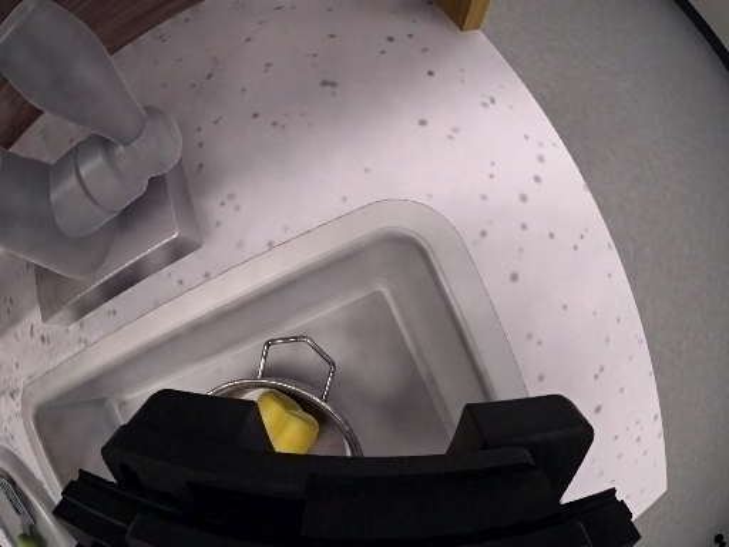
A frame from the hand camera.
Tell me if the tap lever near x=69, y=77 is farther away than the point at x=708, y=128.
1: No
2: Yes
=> 1
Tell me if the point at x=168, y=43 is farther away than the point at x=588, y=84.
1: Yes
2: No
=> 2
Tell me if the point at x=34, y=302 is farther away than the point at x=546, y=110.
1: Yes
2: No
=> 2
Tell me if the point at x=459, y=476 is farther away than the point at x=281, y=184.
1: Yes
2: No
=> 2
